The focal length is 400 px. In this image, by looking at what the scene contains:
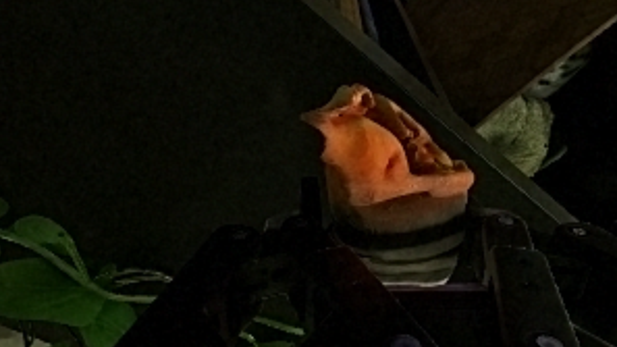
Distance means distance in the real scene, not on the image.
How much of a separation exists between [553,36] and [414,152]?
0.170 metres

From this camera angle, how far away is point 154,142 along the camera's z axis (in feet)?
0.726

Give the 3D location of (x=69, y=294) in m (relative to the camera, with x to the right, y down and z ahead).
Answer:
(-0.148, 0.075, 0.240)

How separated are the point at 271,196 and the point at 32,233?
172 millimetres

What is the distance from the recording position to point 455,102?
290 millimetres

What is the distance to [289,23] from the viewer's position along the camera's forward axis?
17.9 centimetres

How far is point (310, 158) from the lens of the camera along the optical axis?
22.3 cm

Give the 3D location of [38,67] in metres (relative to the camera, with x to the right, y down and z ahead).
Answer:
(-0.136, -0.053, 0.198)

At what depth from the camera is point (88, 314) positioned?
0.243m

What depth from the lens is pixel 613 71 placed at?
330mm

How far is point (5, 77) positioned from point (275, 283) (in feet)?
0.614

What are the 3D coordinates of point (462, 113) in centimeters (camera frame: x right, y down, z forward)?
(10.6, -4.1, 27.7)

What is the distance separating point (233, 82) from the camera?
0.197m

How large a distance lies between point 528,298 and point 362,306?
0.114 feet

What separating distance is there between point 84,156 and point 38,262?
7.8cm

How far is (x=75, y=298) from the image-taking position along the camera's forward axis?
241mm

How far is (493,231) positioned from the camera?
0.381 ft
